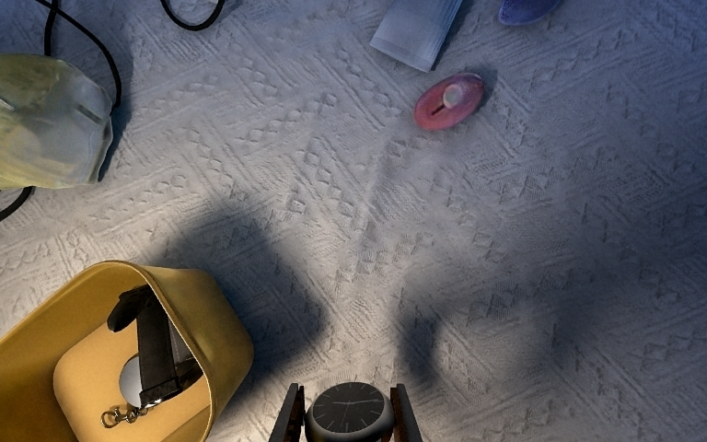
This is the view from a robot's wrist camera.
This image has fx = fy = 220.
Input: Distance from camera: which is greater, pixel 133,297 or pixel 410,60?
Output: Pixel 410,60 is further away.
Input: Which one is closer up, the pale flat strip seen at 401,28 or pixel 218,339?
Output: Closer: pixel 218,339
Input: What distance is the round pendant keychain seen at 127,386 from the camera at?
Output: 154 millimetres or so.
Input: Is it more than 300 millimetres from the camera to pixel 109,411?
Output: No.
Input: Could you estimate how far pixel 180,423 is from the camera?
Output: Roughly 162 millimetres.
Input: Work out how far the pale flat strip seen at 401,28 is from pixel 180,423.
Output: Straight line: 339 millimetres.
